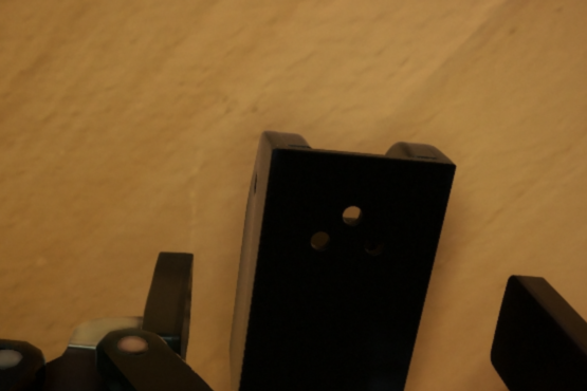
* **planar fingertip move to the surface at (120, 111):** 5.5 centimetres to the left, 2.5 centimetres up
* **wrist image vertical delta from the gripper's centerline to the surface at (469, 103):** 2.8 centimetres up
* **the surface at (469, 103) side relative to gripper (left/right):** right
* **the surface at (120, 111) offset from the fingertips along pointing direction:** 6.7 centimetres
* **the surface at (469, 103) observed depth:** 22.0 centimetres
